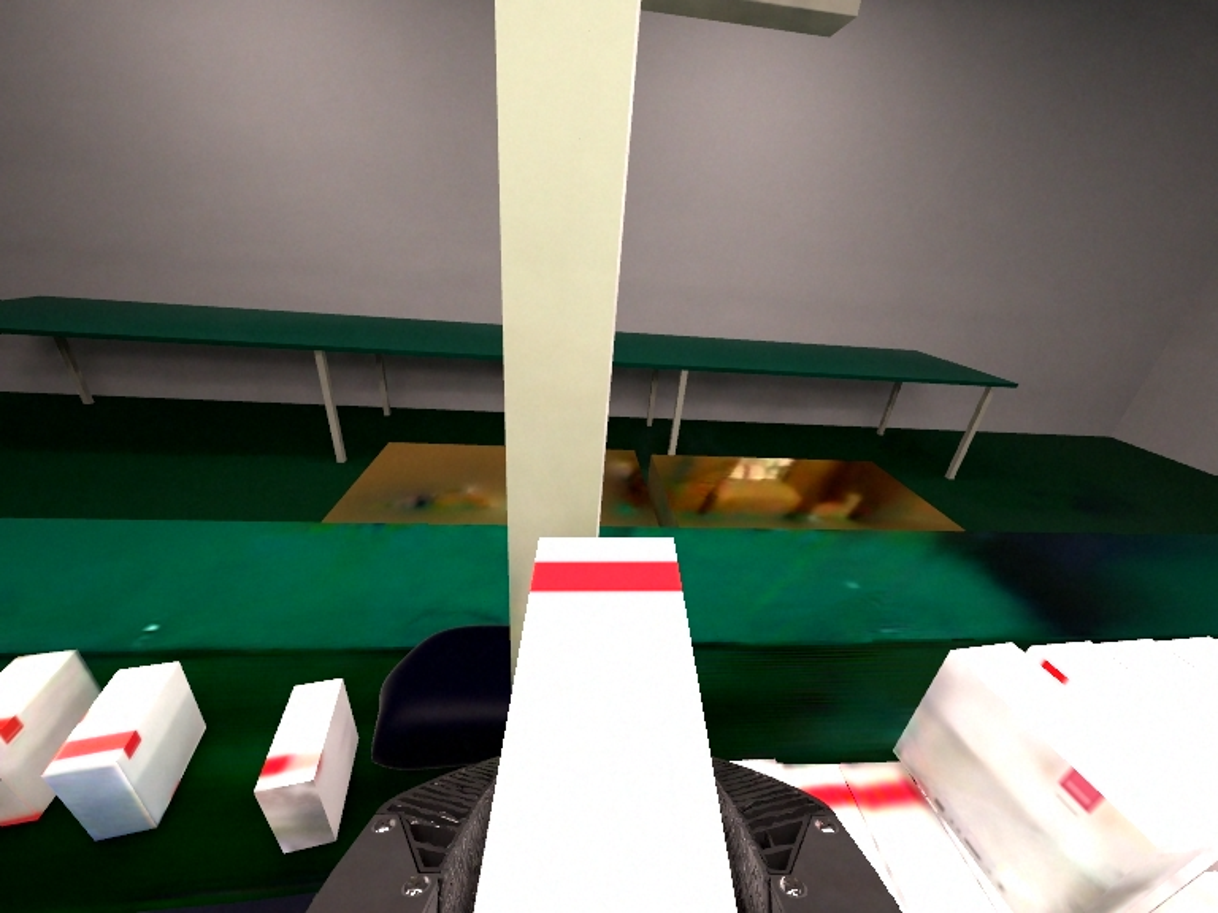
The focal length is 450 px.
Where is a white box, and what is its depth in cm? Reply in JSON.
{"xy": [140, 726], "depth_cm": 51.6}
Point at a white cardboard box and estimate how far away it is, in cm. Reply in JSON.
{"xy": [597, 630], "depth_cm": 16.6}
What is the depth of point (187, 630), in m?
0.784
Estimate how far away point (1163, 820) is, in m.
0.257
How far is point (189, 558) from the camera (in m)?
0.942
